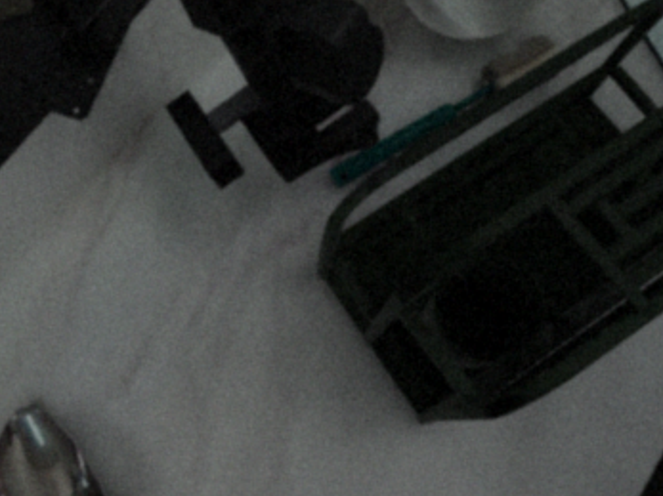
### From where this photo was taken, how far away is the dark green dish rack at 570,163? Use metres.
0.678m

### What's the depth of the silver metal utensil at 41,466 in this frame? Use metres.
0.576m

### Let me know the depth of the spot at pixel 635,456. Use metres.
0.613m

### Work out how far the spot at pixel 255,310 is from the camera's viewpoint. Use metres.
0.629m

